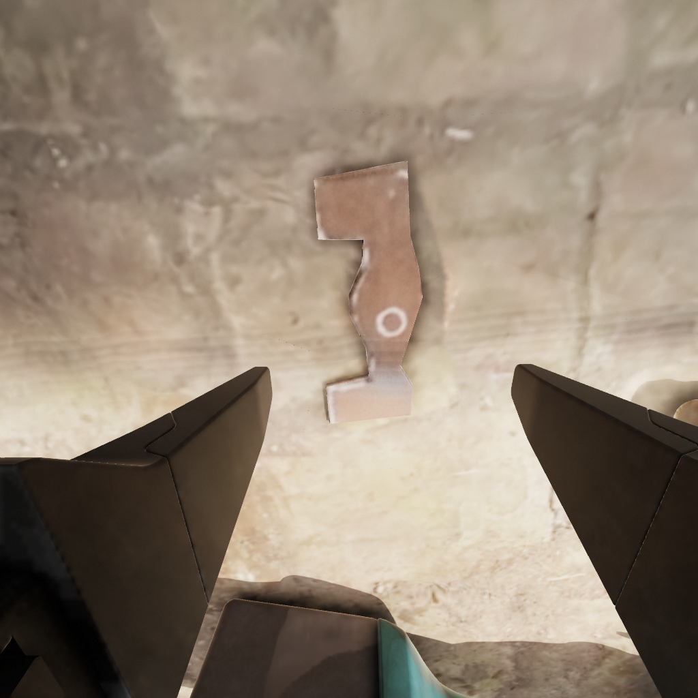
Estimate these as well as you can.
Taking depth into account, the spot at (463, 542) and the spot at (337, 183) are 20 cm apart.
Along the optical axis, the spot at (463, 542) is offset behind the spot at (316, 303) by 5 cm.
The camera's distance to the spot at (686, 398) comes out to 19 cm.
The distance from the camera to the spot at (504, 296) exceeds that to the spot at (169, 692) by 10 cm.
